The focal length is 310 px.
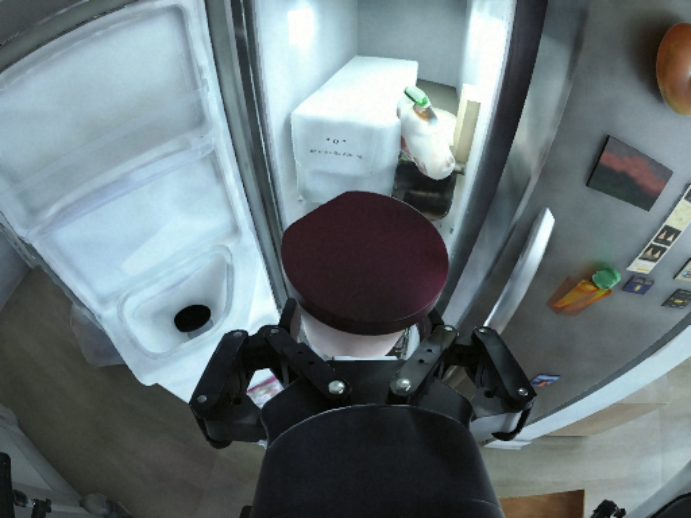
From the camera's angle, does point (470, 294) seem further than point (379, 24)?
No

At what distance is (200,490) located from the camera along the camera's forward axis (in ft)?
3.83

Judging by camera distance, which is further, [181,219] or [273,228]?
[273,228]

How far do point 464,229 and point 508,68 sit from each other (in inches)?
10.95

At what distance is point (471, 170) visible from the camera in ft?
1.46

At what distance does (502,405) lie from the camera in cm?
10.8

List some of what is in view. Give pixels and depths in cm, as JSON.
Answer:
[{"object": "dark blue magnet", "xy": [634, 288], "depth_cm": 31.8}, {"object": "photo strip", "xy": [678, 215], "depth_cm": 21.7}, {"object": "white rounded container", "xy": [416, 145], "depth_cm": 46.1}, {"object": "rectangular landscape magnet", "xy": [610, 169], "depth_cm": 22.3}, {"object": "cream carton", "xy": [467, 116], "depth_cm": 43.0}]

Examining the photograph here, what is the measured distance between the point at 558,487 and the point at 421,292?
6.380 feet

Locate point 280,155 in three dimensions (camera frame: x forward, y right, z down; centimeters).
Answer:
(51.7, -11.5, -18.1)

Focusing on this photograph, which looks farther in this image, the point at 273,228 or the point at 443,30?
the point at 443,30

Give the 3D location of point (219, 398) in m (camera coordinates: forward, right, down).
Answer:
(0.107, -0.050, 0.055)

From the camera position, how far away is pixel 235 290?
0.44m

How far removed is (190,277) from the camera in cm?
47.7

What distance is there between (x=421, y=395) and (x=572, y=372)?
0.70 m

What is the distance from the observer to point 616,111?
0.609ft

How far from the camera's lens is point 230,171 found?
39.3cm

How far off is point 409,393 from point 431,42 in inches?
37.52

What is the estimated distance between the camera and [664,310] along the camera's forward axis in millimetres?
344
